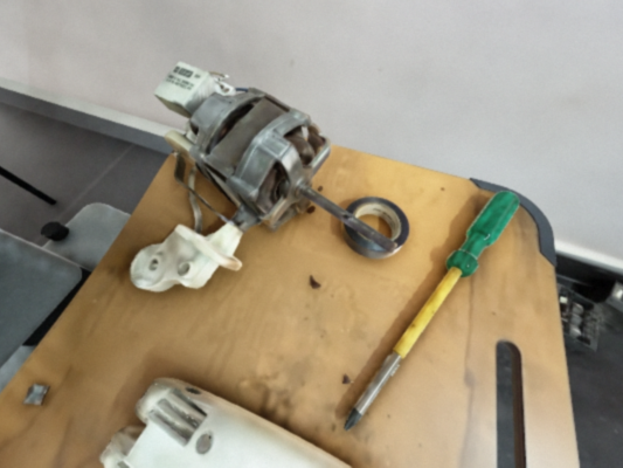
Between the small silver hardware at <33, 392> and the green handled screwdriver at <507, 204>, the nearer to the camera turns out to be the small silver hardware.
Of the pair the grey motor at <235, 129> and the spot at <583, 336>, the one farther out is the spot at <583, 336>.
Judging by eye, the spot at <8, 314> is 0.311 m from the camera.
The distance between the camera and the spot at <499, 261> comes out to 0.220 m.
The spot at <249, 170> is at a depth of 0.163 m.
